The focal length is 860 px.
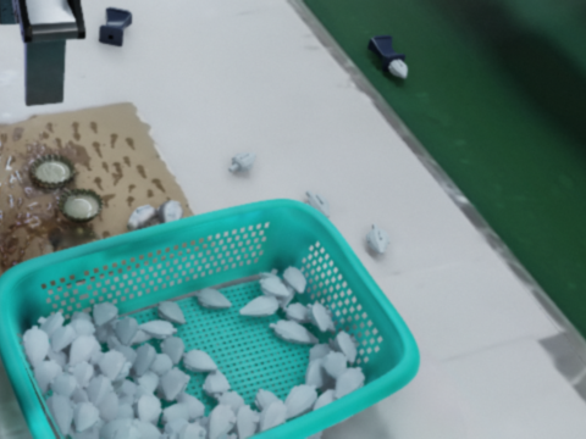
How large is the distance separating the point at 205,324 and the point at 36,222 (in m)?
0.140

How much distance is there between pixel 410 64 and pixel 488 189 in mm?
176

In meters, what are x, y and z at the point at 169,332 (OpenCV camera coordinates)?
(-0.076, 0.069, 0.527)

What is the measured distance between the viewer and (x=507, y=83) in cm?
83.3

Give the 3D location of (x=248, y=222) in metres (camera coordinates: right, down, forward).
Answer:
(-0.029, 0.002, 0.557)

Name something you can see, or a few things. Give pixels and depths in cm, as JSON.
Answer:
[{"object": "green basket", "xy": [22, 300], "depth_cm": 48.4}]

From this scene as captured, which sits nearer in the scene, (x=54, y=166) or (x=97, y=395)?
(x=97, y=395)

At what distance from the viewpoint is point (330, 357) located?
1.706 ft

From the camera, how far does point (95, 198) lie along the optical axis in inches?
23.65

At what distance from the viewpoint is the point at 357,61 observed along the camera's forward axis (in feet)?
2.667

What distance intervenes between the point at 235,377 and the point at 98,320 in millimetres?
89

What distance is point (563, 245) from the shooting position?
67.7 centimetres

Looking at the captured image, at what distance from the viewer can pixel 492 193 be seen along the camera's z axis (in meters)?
0.708

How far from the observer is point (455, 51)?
858 millimetres

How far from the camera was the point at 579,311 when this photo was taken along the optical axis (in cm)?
62.8

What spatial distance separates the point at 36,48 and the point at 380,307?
0.848ft

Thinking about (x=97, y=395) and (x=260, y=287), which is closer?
(x=97, y=395)

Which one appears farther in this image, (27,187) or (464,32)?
(464,32)
